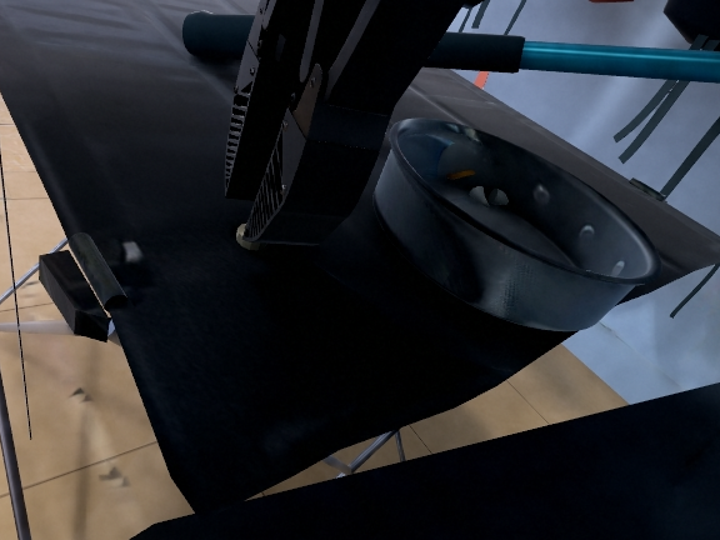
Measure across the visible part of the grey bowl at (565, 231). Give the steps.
Actual span ≈ 13.2 cm
Opposite edges: (382, 169), (628, 292)
Apparent span = √((628 − 382)² + (292 − 169)²) = 275 px
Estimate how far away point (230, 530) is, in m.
0.220
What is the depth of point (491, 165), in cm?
35.2
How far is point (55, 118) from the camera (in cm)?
26.1
